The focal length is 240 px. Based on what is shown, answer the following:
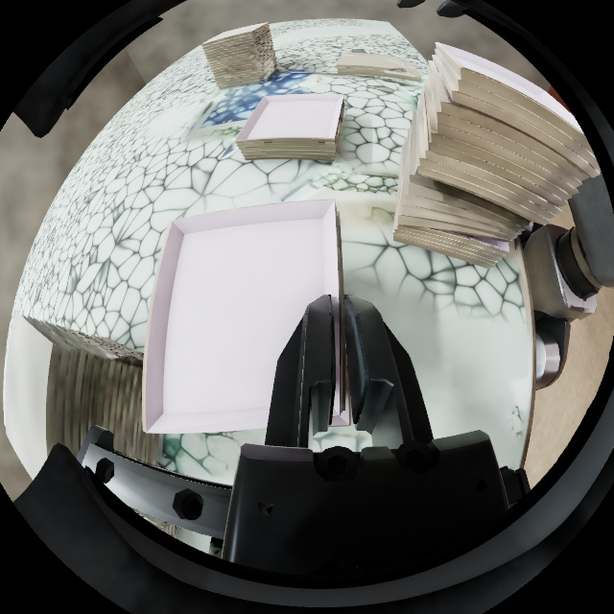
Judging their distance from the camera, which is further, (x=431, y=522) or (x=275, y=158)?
(x=275, y=158)

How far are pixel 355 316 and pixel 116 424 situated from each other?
17.3 cm

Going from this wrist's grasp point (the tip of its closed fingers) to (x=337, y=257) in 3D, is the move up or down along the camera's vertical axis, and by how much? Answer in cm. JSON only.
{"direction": "up", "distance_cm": 1.8}

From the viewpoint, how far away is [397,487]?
0.02m

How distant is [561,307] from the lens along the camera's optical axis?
0.18 metres

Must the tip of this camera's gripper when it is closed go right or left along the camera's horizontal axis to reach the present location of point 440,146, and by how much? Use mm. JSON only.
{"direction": "right", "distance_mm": 51}

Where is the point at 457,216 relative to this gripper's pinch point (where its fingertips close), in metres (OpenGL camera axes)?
(0.092, 0.060, -0.035)

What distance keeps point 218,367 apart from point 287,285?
0.05 m

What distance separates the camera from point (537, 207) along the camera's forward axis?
0.09 meters

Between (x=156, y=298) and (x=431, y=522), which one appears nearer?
(x=431, y=522)

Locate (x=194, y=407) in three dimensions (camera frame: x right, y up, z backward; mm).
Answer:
(-55, -49, -104)

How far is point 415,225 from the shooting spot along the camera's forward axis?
0.502 feet

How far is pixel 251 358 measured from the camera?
10.6 centimetres

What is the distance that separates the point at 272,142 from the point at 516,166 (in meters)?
0.21

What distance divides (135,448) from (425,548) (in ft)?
0.69

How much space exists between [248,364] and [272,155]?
0.23 metres

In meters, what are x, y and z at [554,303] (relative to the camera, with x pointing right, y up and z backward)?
(0.312, 0.004, -0.194)

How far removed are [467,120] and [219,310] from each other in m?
0.15

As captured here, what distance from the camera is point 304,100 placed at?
8.85 inches

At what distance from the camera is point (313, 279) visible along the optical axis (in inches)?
4.41

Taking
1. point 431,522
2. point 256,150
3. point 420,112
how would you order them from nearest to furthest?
point 431,522, point 420,112, point 256,150

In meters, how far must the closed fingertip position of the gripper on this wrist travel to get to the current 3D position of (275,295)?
0.03

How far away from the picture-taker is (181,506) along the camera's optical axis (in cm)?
2.8

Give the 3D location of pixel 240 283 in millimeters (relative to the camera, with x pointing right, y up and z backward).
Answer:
(-33, 12, -116)

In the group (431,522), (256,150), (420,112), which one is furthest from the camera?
(256,150)

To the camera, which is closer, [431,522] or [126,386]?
[431,522]

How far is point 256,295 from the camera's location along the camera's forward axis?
114 millimetres
